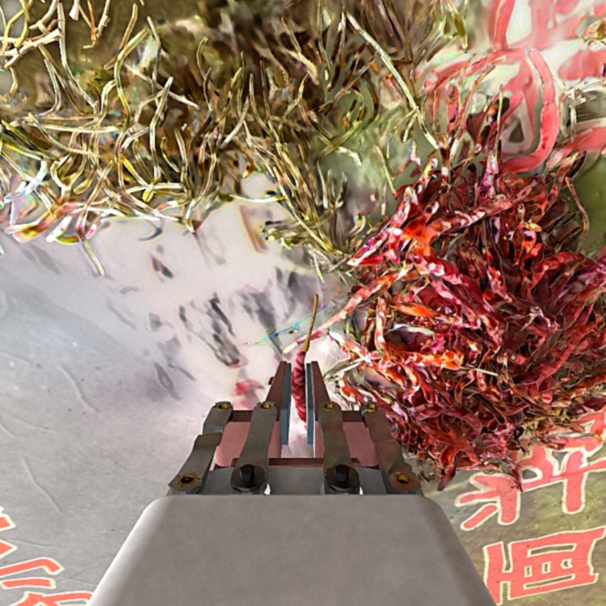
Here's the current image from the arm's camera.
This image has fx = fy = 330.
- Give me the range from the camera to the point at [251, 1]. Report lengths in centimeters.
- 21.5 cm
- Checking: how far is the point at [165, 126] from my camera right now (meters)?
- 0.236 m
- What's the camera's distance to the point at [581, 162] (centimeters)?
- 26.1 cm
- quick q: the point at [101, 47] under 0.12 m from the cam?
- no
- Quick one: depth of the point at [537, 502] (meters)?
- 0.416 m
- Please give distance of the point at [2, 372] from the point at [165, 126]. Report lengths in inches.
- 10.7 in
